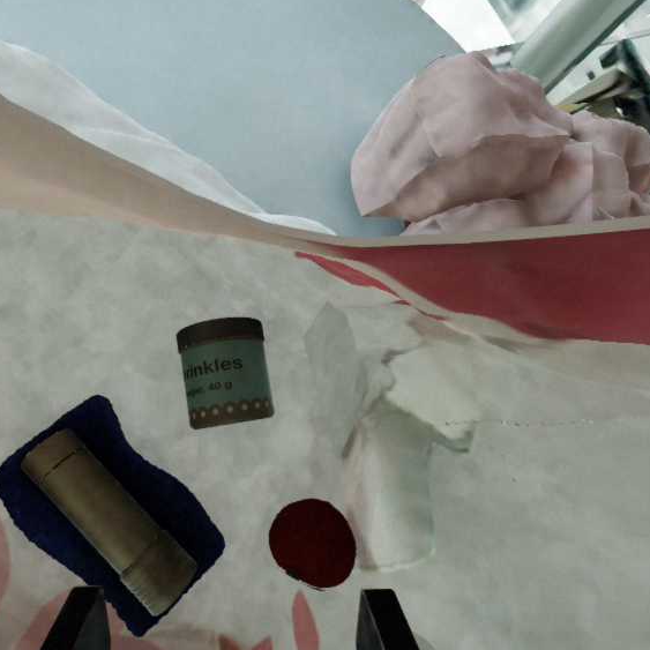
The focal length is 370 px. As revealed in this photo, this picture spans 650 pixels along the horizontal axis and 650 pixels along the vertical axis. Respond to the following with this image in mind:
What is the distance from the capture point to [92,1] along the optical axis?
26.8 centimetres

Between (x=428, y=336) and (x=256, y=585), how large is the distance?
165 mm

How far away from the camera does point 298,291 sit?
0.554ft

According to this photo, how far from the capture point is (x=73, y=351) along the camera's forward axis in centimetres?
18.8

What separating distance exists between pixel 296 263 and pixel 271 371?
0.104 meters

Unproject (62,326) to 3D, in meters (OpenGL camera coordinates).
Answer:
(-0.158, -0.002, -0.190)

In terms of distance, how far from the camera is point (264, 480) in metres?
0.209

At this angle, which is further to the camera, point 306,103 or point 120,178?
point 306,103

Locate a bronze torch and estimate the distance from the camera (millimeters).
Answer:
(164, 574), 138 millimeters

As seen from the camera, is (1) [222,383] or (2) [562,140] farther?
(2) [562,140]

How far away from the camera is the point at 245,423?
0.215 meters

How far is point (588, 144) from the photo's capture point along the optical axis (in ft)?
0.876

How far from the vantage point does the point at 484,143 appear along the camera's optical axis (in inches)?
9.04

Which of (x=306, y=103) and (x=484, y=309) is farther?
(x=306, y=103)

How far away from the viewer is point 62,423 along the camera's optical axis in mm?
160

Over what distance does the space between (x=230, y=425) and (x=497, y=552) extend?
0.142 meters

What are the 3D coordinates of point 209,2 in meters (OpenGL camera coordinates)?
(-0.100, 0.247, -0.307)

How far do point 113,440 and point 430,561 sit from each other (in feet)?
0.573
